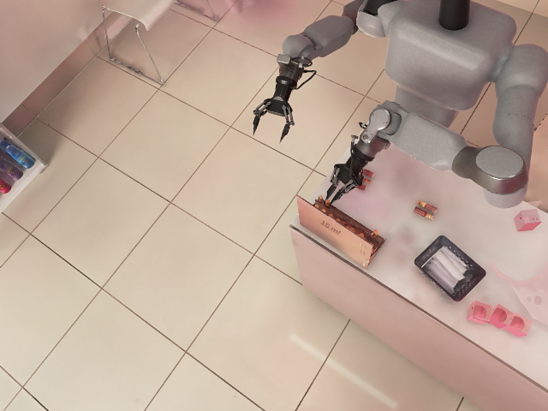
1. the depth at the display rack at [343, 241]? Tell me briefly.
The range from the camera to the display rack at [343, 241] is 1.26 metres.
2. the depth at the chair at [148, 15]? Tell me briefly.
The range from the camera to the chair at [148, 15] is 2.34 metres.
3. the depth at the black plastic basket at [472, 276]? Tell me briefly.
The range from the camera to the black plastic basket at [472, 276] is 1.27 metres.
